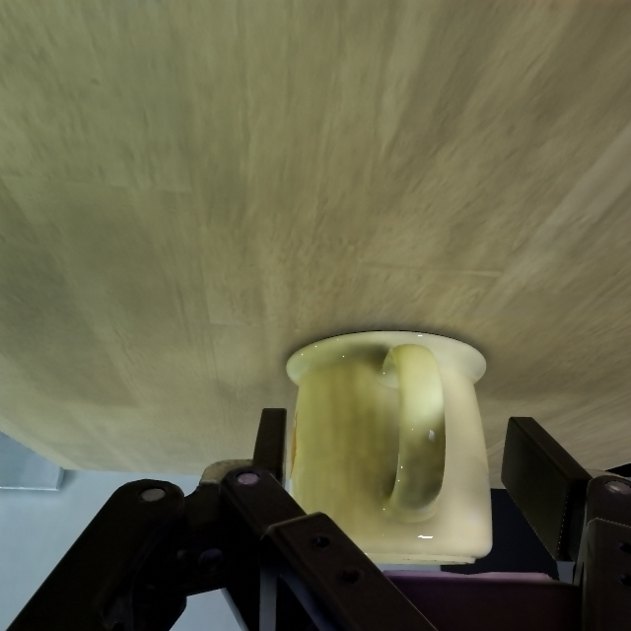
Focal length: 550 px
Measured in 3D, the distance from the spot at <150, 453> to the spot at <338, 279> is 13.8 inches.
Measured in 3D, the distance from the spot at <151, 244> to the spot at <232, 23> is 3.4 inches.
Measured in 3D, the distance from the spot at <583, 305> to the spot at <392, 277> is 3.0 inches.
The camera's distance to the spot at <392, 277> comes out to 7.5 inches.
